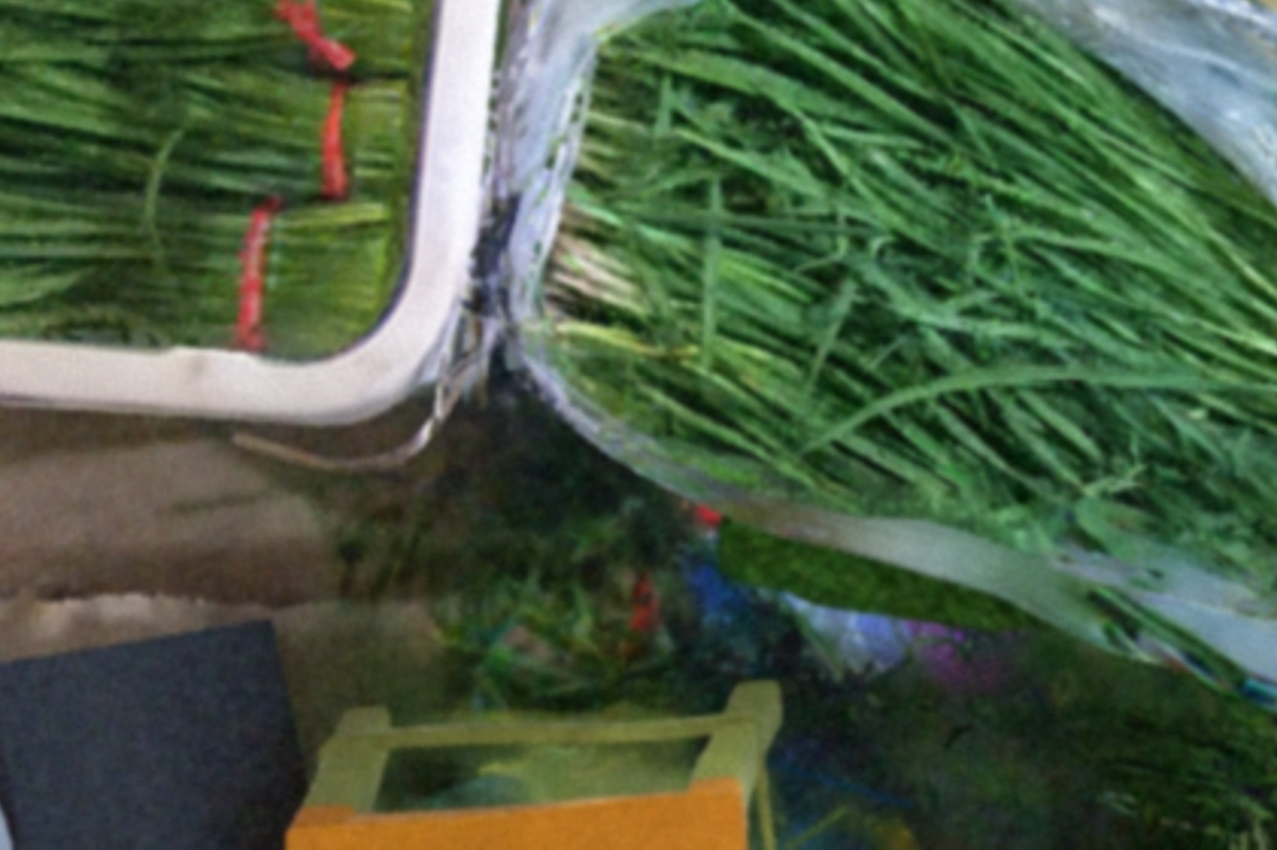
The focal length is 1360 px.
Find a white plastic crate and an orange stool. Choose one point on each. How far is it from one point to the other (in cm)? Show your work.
White plastic crate: at (89, 384), depth: about 54.2 cm
Orange stool: at (362, 745), depth: about 76.5 cm
Gap across the image: about 23.0 cm
Depth gap = 76.5 - 54.2 = 22.3 cm
Total distance = sqrt(gap across the image^2 + depth gap^2) = sqrt(23.0^2 + 22.3^2) = 32.0 cm
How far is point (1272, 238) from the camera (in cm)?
77.6
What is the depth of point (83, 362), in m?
0.544
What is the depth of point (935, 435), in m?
0.744
